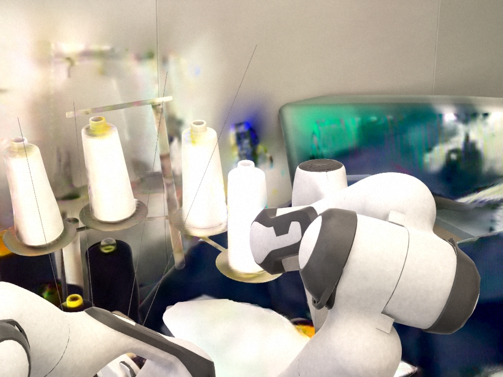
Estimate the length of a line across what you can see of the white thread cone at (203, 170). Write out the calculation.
Physical size ≈ 20.5 cm
Opposite edges: (203, 120), (205, 227)
Size in pixels = √((205 - 203)² + (227 - 120)²) = 107 px
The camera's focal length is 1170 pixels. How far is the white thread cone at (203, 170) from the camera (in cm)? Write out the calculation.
Depth = focal length × physical size / size in pixels = 1170 × 20.5 / 107 = 224.2 cm
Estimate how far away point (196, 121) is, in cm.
216.9
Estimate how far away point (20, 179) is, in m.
2.083
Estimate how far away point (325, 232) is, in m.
1.345
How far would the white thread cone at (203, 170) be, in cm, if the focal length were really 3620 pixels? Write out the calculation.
Depth = focal length × physical size / size in pixels = 3620 × 20.5 / 107 = 693.6 cm
